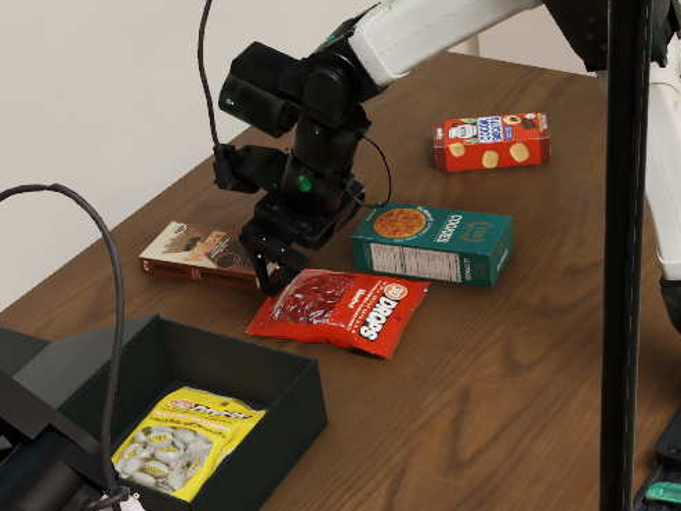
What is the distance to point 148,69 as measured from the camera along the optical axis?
5.312 ft

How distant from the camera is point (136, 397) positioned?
1225 mm

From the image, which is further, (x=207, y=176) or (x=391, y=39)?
(x=207, y=176)

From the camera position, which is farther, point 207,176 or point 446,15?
point 207,176

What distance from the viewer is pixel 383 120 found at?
1.68 metres

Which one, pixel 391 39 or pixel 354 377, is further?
pixel 354 377

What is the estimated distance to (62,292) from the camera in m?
1.44

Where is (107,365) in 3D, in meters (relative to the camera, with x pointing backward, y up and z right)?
(-1.180, -0.101, -0.214)

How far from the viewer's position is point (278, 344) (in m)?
1.30

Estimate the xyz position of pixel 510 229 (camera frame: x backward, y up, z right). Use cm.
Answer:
(-137.0, 2.8, 18.4)

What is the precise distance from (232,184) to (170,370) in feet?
0.66

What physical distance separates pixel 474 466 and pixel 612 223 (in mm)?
425

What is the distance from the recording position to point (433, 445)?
45.28 inches

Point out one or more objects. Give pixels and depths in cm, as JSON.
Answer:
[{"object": "teal cookie box", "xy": [485, 254], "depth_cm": 131.4}, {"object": "red biscuit box", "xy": [481, 133], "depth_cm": 154.1}, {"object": "red candy bag", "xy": [314, 297], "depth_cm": 131.5}, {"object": "long black bar", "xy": [629, 282], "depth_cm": 76.5}]

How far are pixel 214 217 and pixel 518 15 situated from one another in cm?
82.1

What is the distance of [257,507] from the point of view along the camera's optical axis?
110.7cm

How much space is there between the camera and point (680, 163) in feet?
3.20

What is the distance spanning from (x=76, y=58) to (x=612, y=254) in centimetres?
91.9
